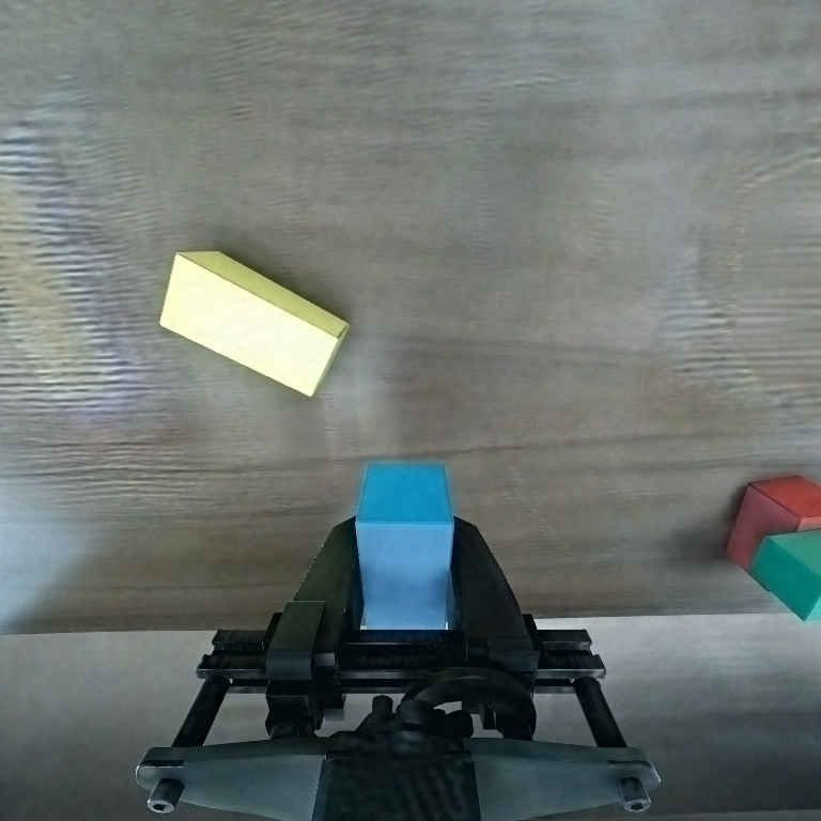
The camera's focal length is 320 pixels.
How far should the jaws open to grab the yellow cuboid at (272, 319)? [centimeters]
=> 3.7 cm
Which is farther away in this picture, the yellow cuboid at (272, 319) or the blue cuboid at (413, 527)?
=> the yellow cuboid
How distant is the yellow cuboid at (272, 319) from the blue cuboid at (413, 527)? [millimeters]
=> 90 mm
